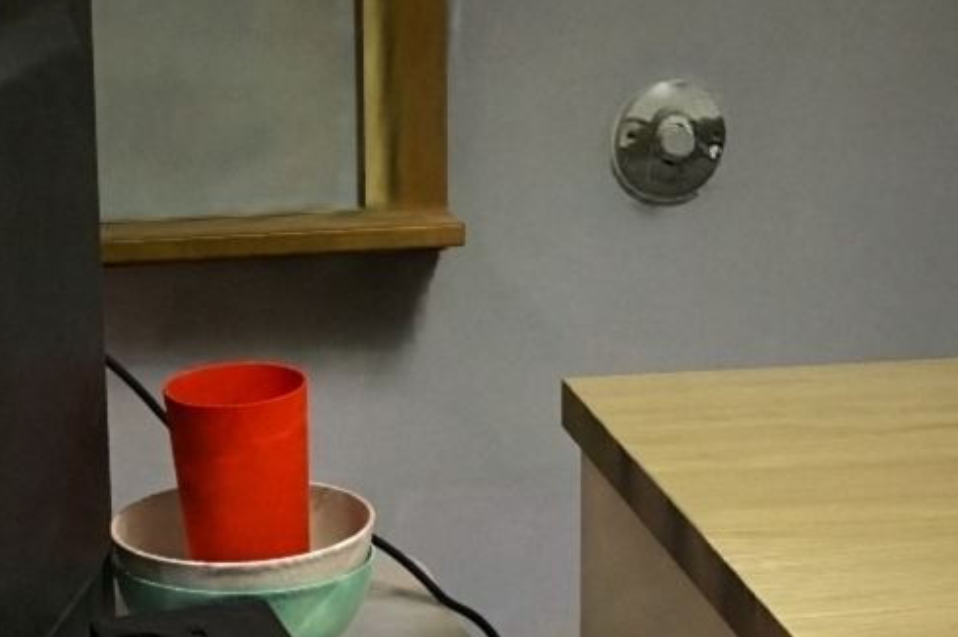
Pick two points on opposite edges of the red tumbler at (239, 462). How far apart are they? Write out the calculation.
True size ~ 7.5 cm
Edges: (174, 466), (308, 459)
Size in the image = sqrt((308 - 174)**2 + (466 - 459)**2) = 134 px
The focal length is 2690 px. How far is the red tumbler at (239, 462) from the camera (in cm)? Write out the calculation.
Depth = focal length * true size / size in the image = 2690 * 7.5 / 134 = 150.6 cm
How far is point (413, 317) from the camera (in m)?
1.761
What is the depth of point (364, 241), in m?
1.667
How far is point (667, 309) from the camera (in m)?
1.788
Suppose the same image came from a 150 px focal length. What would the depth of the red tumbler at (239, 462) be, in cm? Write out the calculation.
Depth = focal length * true size / size in the image = 150 * 7.5 / 134 = 8.4 cm
